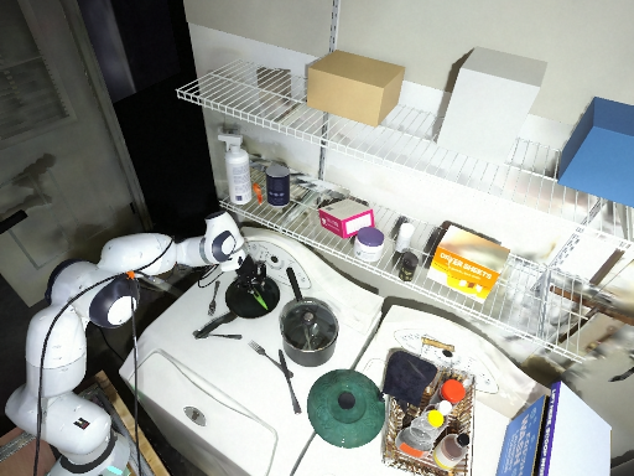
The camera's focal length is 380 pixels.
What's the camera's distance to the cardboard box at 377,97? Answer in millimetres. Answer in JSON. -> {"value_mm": 985}
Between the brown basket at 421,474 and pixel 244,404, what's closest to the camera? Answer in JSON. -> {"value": "brown basket at 421,474"}
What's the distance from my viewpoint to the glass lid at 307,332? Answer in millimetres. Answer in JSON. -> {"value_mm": 1209}
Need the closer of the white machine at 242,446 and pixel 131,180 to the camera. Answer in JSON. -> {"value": "white machine at 242,446"}
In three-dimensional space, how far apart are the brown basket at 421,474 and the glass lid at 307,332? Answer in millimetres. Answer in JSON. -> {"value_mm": 487}
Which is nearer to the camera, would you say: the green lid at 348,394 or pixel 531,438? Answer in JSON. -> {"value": "pixel 531,438"}
